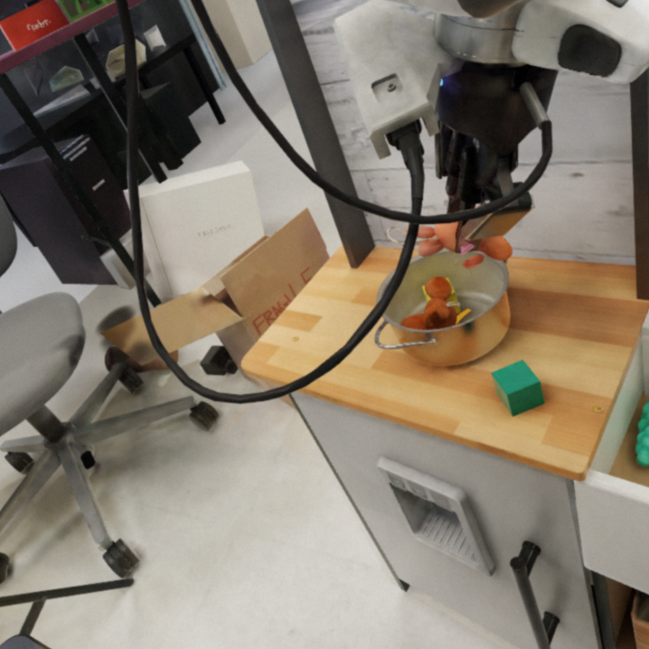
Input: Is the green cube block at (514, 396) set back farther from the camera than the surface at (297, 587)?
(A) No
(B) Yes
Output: A
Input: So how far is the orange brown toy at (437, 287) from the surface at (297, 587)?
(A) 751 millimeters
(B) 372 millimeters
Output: A
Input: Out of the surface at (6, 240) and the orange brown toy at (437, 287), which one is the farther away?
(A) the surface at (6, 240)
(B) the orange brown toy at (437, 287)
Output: A
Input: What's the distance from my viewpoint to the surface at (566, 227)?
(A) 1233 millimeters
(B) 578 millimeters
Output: B
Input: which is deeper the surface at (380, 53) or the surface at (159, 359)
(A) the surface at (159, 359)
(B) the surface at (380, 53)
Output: A
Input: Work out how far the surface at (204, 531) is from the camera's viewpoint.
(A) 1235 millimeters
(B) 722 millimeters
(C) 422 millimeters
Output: A
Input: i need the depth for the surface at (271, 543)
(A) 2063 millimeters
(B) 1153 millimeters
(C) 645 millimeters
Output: B
